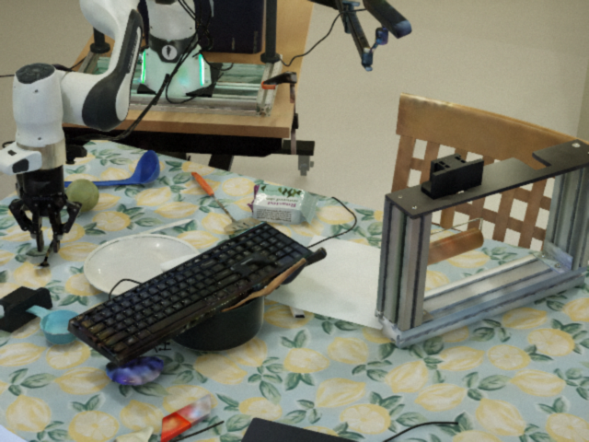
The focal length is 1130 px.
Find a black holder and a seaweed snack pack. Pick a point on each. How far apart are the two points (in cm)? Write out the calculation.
Black holder: pixel (450, 168), depth ≈ 182.7 cm
Seaweed snack pack: pixel (279, 203), depth ≈ 227.8 cm
Gap across the image ≈ 28.7 cm
Depth gap = 227.8 − 182.7 = 45.1 cm
Distance = √(gap across the image² + depth gap²) = √(28.7² + 45.1²) = 53.5 cm
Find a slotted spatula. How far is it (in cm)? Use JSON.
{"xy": [195, 174], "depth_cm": 243.3}
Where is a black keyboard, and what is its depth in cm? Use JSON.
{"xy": [205, 280], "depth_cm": 191.0}
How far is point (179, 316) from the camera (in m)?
1.823
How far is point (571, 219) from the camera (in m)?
2.041
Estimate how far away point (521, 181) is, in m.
1.888
